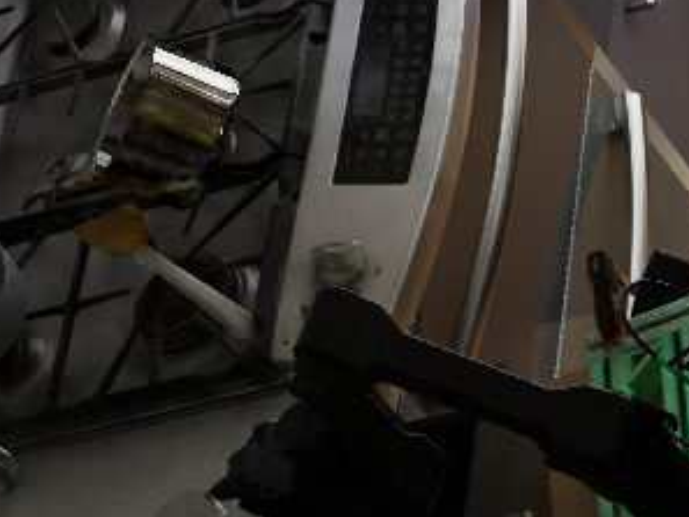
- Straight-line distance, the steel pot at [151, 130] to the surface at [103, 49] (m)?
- approximately 0.45 m
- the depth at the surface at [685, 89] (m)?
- approximately 5.27 m
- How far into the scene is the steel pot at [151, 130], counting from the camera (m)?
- approximately 4.33 m
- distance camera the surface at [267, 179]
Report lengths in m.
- approximately 4.36 m
